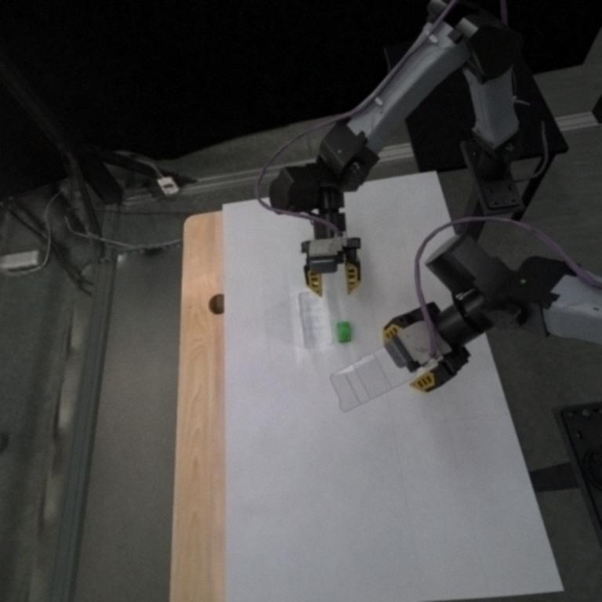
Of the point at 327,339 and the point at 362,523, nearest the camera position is the point at 362,523.
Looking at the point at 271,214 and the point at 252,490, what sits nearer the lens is the point at 252,490.
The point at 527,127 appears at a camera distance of fifty-one inches.
